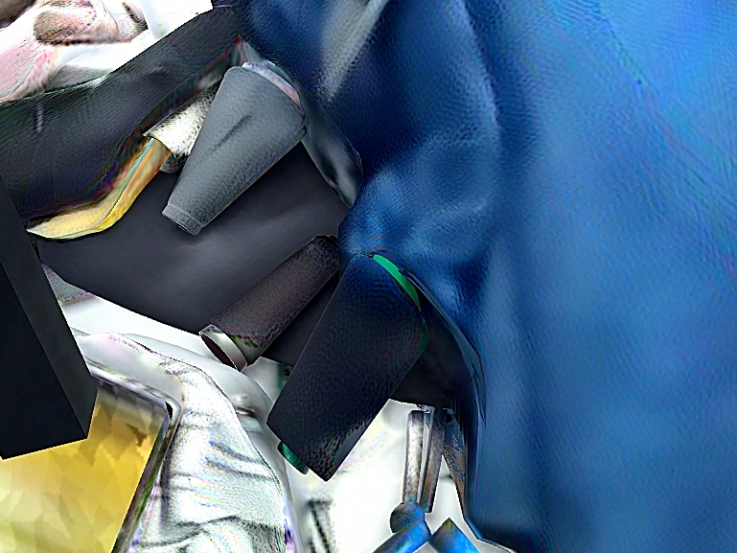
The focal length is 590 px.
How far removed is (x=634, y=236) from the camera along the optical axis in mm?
242

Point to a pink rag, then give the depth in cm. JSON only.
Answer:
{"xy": [26, 41], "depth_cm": 42.5}

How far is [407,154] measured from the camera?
1.048ft

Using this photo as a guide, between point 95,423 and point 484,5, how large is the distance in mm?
265

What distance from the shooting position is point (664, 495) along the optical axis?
0.816 ft

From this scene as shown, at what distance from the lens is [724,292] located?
241 millimetres

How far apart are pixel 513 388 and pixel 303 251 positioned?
14.9 cm

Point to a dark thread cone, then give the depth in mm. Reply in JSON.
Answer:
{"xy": [277, 300], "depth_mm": 325}

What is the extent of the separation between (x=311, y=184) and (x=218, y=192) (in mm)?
66

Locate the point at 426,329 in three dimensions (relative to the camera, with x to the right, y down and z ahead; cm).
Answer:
(2.9, 2.7, 29.8)

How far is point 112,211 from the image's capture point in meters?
0.373

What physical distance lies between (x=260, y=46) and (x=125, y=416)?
258 mm

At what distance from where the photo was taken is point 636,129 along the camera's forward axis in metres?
0.260

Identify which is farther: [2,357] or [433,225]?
[433,225]

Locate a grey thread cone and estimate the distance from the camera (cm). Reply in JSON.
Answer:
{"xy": [259, 123], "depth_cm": 36.4}

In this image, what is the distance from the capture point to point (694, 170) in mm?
257

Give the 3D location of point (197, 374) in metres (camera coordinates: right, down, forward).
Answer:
(-0.080, 0.046, 0.270)

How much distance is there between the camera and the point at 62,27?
0.436 metres

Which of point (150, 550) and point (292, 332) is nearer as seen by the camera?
point (150, 550)
